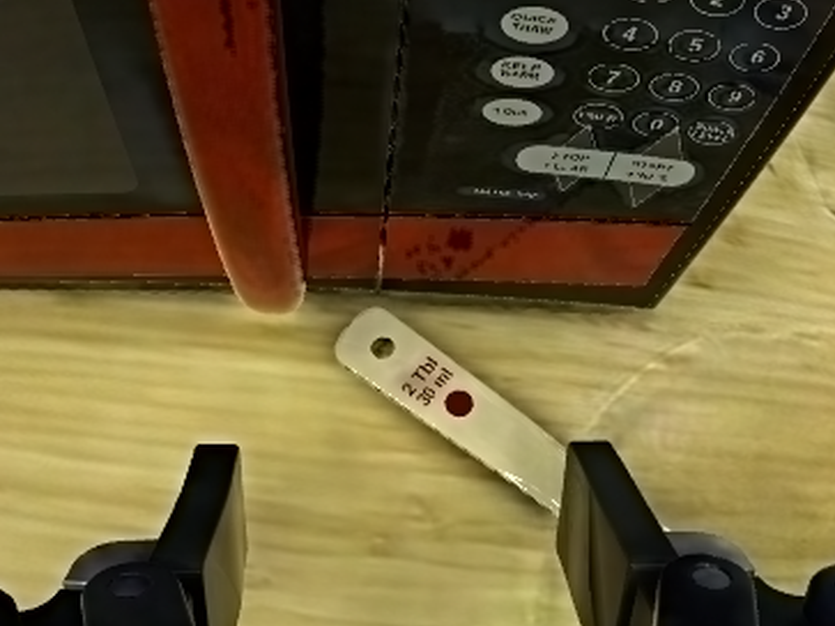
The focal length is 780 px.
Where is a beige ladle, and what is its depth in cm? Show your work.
Location: (516, 449)
Edges: (442, 434), (480, 380)
Apparent span = √((480 - 442)² + (434 - 380)²) = 66 px
Actual span ≈ 2.4 cm
Distance = focal length × actual span / apparent span = 780 × 2.4 / 66 = 28.4 cm
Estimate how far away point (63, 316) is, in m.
0.294
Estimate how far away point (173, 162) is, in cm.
20.1
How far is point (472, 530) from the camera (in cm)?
27.1
